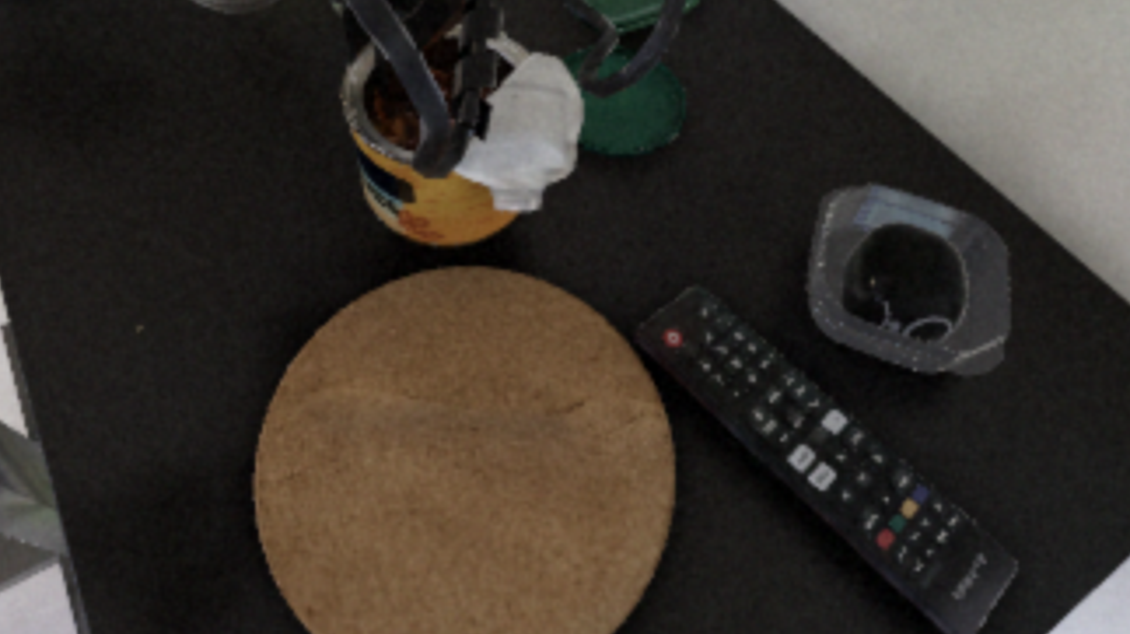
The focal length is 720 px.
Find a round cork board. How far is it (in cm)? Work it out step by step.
Position in the image: (530, 537)
Edge pixels: (255, 481), (674, 481)
Size in the image = 674 - 255 = 419 px
True size ~ 18.0 cm
Depth = focal length * true size / size in the image = 720 * 18.0 / 419 = 30.9 cm
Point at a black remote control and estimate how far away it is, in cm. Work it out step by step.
Position in the image: (813, 432)
Edge pixels: (797, 494), (860, 425)
Size in the image = sqrt((860 - 797)**2 + (494 - 425)**2) = 93 px
True size ~ 4.2 cm
Depth = focal length * true size / size in the image = 720 * 4.2 / 93 = 32.5 cm
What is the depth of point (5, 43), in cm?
46.0
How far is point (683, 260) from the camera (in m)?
0.385
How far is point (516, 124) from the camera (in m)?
0.287
